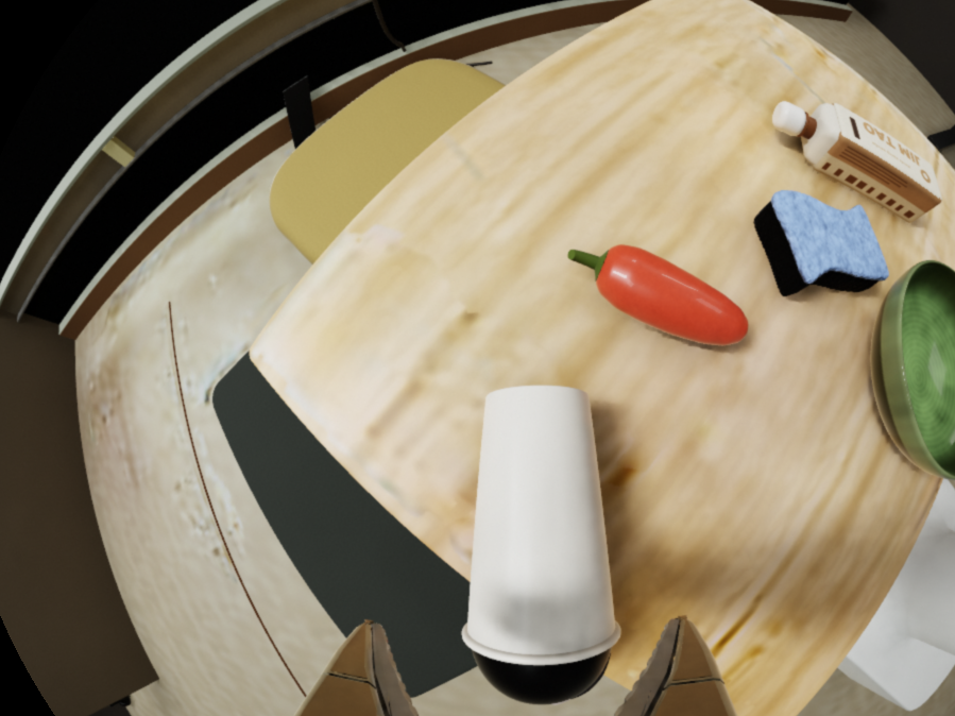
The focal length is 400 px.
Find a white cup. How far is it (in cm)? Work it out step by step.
Position in the image: (532, 457)
Endpoints: (474, 525), (604, 525)
Size in the image = 604 - 474 = 130 px
Real size: about 7.0 cm
Distance = focal length * real size / size in the image = 400 * 7.0 / 130 = 21.5 cm
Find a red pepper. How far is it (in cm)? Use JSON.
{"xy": [716, 316], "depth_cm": 24.2}
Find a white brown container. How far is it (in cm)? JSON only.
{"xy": [837, 140], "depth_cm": 25.1}
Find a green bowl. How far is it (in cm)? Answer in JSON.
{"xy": [915, 331], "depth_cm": 25.8}
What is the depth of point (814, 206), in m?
0.25
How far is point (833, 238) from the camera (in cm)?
24.6
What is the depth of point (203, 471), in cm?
72.2
